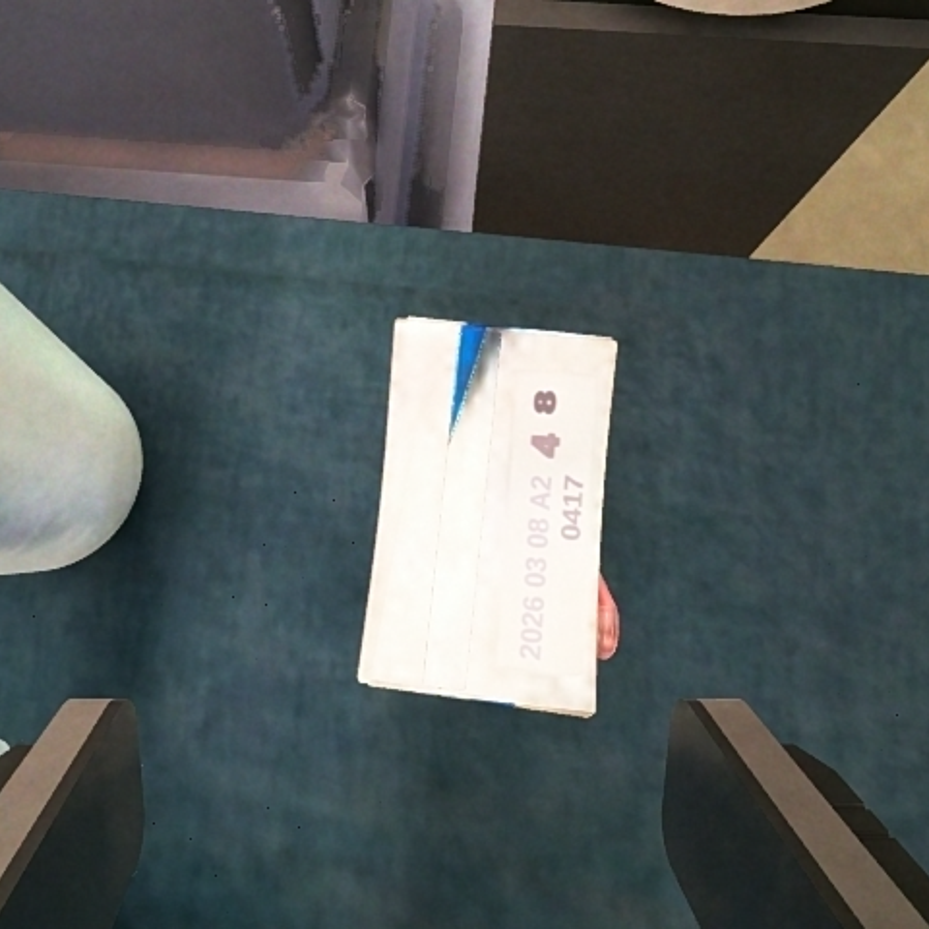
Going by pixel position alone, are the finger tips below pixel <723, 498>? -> Yes.
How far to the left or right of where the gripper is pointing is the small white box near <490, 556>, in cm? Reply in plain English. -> The lateral offset of the small white box near <490, 556> from the gripper fingertips is 1.5 cm to the right.
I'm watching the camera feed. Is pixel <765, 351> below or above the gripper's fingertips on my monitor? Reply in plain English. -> Pixel <765, 351> appears above the gripper's fingertips in the image.
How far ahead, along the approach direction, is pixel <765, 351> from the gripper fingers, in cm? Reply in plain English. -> The forward distance from the fingertips along the gripper's axis to pixel <765, 351> is 16.1 cm.
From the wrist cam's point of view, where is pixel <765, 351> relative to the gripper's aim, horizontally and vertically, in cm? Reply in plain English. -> Pointing the fingers straight at pixel <765, 351> calls for a shift of 11.2 cm to the right and 3.1 cm up.
